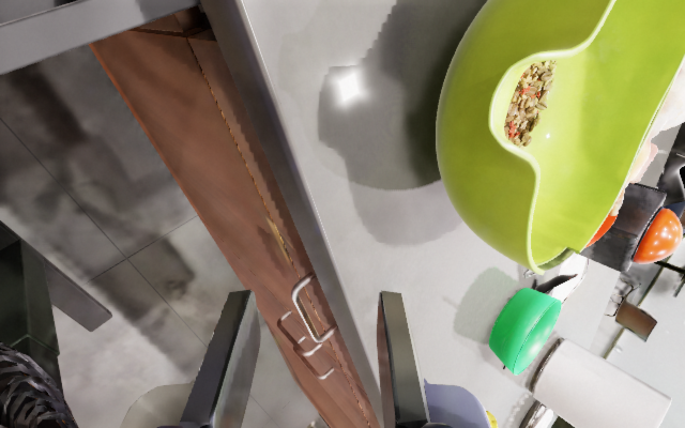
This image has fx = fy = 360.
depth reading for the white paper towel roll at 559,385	802 mm
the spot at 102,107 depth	869 mm
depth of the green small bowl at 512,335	456 mm
